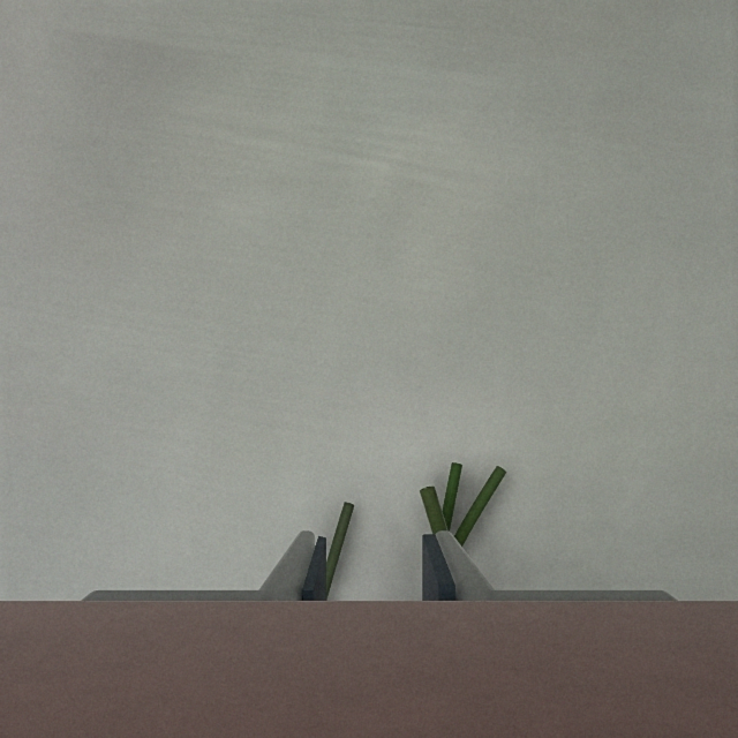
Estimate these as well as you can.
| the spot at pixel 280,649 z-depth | 7.3 centimeters |
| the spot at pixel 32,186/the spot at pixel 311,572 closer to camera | the spot at pixel 311,572 |
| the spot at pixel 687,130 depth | 30.2 centimeters |
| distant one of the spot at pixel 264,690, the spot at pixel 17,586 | the spot at pixel 17,586 |
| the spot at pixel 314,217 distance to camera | 31.6 centimeters |
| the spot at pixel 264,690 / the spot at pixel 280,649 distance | 1.0 centimeters |
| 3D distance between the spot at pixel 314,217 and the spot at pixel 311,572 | 19.7 centimeters |
